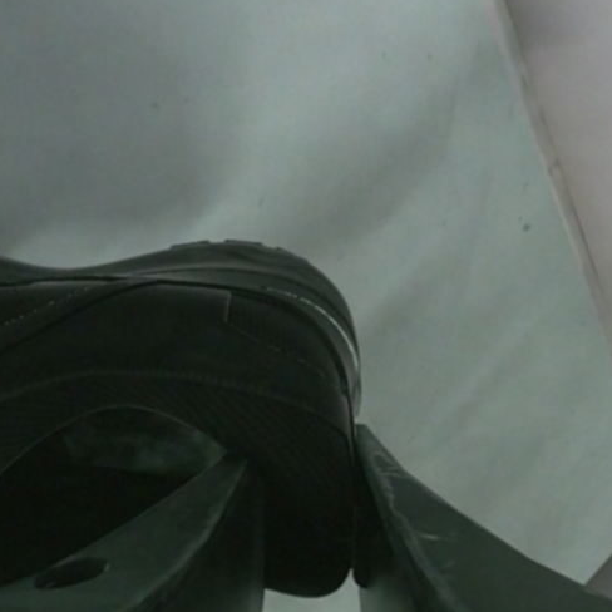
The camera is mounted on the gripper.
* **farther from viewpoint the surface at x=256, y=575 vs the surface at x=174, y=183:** The surface at x=174, y=183
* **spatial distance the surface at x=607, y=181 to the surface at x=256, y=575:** 408 millimeters
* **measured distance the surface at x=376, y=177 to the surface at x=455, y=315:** 139 millimeters
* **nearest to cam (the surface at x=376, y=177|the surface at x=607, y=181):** The surface at x=376, y=177
